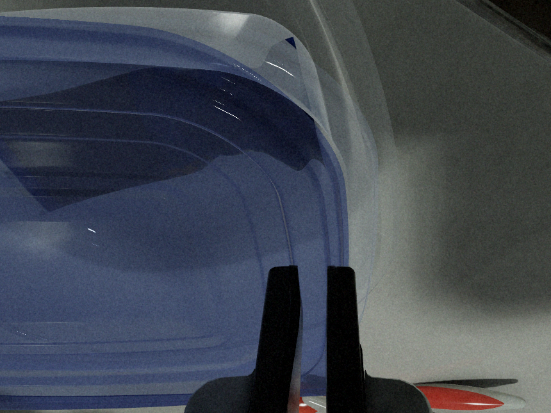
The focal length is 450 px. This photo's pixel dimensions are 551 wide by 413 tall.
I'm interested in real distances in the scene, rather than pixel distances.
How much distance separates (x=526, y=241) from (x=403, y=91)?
100 mm

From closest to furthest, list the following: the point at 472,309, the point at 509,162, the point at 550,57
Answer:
the point at 550,57, the point at 509,162, the point at 472,309

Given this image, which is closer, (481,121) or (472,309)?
(481,121)

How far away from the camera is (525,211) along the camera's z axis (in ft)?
0.622

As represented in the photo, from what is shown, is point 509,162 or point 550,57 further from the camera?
point 509,162

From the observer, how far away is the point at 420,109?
0.539ft

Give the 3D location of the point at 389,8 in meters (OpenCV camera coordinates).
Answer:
(0.037, -0.063, 0.144)

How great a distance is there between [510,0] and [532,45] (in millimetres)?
363

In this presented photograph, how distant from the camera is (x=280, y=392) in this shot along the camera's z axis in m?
0.078

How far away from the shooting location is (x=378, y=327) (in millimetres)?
252

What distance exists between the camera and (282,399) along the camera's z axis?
0.252 feet

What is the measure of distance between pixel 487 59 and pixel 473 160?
4.1 cm

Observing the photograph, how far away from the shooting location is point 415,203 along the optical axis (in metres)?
0.192

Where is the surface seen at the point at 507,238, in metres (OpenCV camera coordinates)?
(0.109, 0.015, 0.200)

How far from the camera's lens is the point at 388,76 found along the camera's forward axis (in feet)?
0.518

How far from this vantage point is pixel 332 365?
81 millimetres

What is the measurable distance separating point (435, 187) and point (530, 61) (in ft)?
0.195

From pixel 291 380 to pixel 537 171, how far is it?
0.488 ft

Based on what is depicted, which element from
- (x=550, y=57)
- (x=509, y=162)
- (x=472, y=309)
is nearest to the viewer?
(x=550, y=57)

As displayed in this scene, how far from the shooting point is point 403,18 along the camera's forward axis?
145 millimetres

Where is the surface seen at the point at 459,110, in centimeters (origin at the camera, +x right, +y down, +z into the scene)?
(6.8, -3.6, 16.3)
